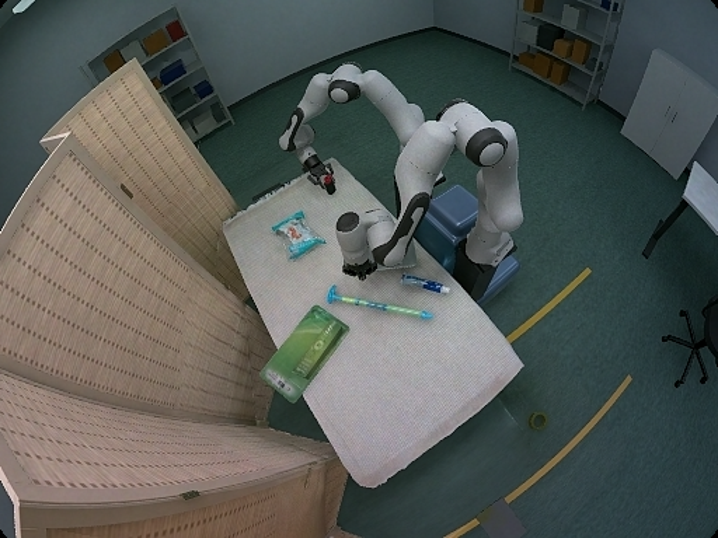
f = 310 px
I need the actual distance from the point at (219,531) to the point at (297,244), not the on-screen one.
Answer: 112.0 cm
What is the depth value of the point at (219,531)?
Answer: 36.9 cm
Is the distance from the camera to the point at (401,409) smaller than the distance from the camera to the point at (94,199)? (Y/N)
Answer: N
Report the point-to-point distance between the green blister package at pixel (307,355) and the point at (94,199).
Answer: 86.7 cm
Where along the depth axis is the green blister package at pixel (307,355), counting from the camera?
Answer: 108.1 cm
